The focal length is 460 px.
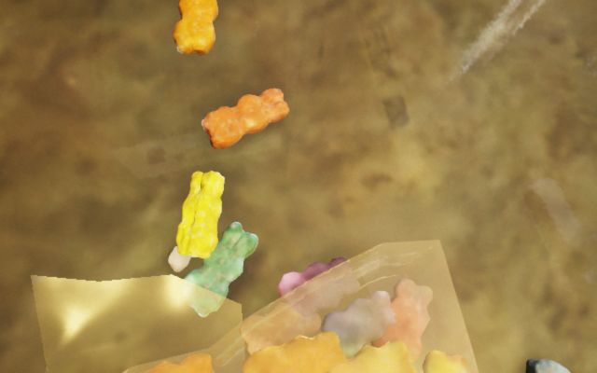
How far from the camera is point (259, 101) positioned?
15.3 centimetres

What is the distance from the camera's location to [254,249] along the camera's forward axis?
0.14 meters

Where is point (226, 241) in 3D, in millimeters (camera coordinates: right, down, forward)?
(-22, 17, 142)

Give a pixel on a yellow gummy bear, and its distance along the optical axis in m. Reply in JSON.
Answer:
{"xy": [206, 207], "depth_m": 0.139}

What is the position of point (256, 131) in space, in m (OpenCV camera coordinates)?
(-0.014, -0.019, 0.155)

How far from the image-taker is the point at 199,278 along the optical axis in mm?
138

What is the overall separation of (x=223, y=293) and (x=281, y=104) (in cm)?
6.4

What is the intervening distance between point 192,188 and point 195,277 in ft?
0.09

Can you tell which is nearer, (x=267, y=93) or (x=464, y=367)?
(x=464, y=367)

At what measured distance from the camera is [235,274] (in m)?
0.14

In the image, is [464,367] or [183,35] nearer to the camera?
[464,367]

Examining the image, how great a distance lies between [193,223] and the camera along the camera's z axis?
0.14 metres

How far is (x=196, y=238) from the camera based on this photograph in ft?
0.45

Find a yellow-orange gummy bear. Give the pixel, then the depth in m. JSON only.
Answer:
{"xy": [199, 33], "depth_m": 0.158}

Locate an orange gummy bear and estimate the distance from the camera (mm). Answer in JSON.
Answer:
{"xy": [259, 110], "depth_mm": 152}

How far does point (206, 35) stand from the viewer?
158 mm

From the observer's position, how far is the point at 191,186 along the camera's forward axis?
14.6 cm

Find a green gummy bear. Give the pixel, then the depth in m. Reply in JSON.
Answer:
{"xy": [232, 241], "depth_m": 0.142}

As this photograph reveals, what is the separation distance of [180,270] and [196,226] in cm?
1.6
